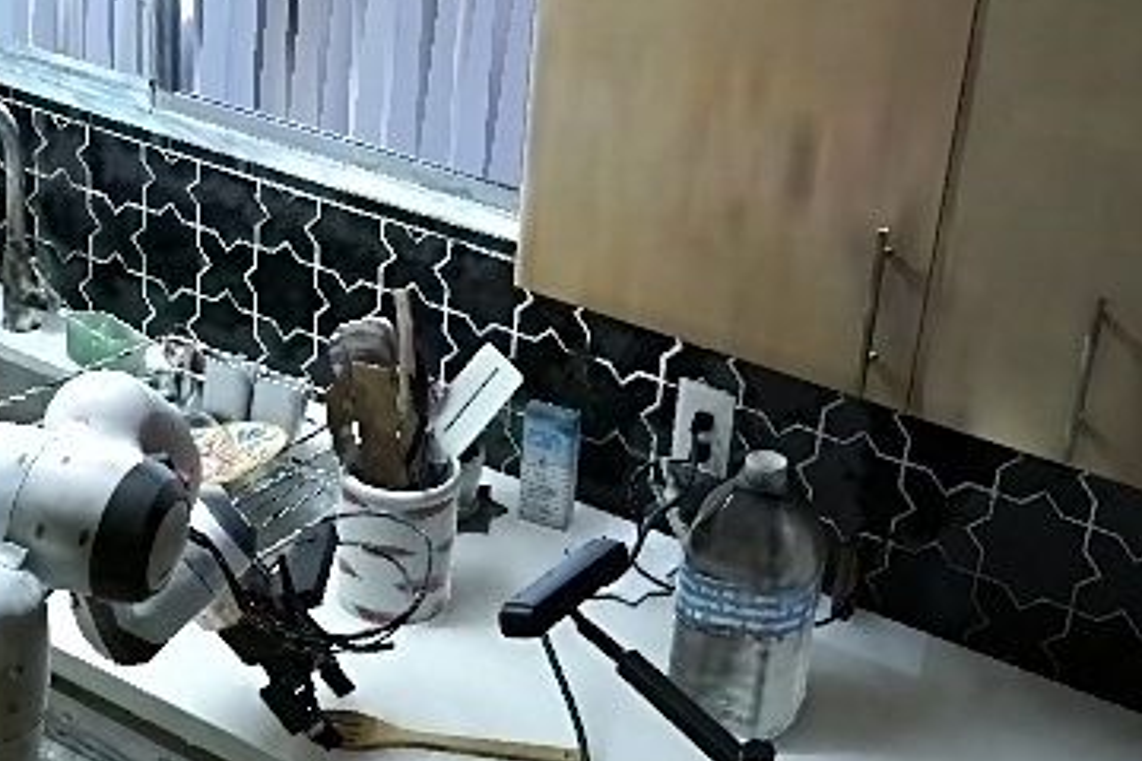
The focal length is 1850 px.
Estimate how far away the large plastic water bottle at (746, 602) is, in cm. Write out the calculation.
Physical size ≈ 14.8 cm
Opposite edges: (676, 591), (814, 614)
Size in pixels = √((814 − 676)² + (614 − 591)²) = 140 px
Depth = focal length × physical size ÷ size in pixels = 1850 × 14.8 ÷ 140 = 195.6 cm
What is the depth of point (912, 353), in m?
1.74
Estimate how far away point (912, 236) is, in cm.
169.9
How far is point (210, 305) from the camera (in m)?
2.67
